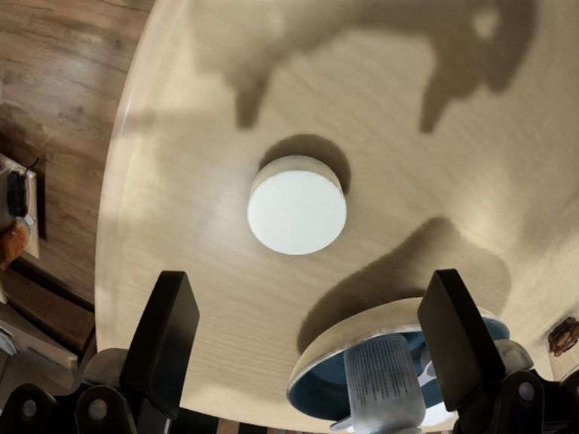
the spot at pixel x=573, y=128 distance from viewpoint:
111 mm
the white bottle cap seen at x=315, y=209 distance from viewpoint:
123 mm
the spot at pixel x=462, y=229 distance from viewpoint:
150 mm
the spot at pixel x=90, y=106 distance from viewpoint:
806 mm
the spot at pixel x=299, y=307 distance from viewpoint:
183 mm
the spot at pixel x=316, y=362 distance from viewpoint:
154 mm
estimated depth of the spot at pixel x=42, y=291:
1211 mm
